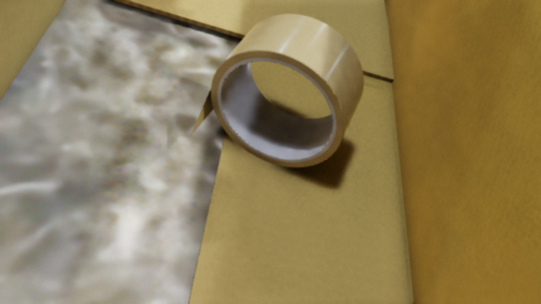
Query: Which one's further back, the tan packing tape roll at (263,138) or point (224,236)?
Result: the tan packing tape roll at (263,138)
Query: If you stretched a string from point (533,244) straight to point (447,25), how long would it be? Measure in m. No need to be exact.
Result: 0.20 m
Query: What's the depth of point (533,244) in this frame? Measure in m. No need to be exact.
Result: 0.23 m
